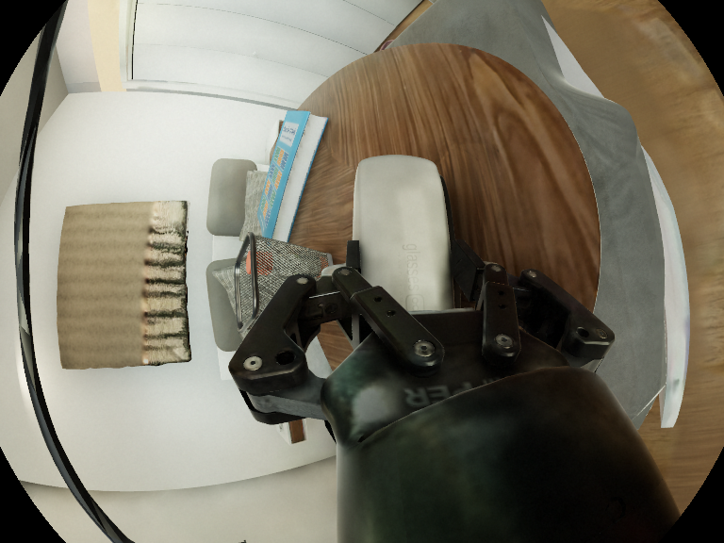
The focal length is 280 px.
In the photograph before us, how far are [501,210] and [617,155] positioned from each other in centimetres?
60.4

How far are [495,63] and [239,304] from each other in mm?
381

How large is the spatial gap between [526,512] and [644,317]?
666mm

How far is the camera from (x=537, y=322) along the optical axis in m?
0.118

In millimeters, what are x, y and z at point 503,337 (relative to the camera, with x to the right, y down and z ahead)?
(43, 20, 75)

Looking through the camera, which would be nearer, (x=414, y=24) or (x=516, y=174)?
(x=516, y=174)

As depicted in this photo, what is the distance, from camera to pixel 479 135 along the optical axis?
185mm

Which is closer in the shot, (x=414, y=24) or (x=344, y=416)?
(x=344, y=416)

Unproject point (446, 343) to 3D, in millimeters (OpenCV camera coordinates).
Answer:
(27, 23, 83)

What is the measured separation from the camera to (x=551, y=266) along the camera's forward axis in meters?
0.142

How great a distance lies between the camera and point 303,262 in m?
0.313

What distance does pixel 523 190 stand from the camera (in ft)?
0.517

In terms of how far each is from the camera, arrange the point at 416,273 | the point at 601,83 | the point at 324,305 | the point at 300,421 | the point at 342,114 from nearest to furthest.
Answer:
the point at 324,305 → the point at 416,273 → the point at 342,114 → the point at 601,83 → the point at 300,421

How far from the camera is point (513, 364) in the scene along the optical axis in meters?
0.073

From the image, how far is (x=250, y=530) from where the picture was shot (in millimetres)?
1046

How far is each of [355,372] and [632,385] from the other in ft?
2.144

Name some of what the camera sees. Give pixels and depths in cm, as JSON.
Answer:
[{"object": "blue book", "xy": [291, 169], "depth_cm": 41.5}, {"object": "wire mesh container", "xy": [255, 285], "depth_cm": 25.7}]

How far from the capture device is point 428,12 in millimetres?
737
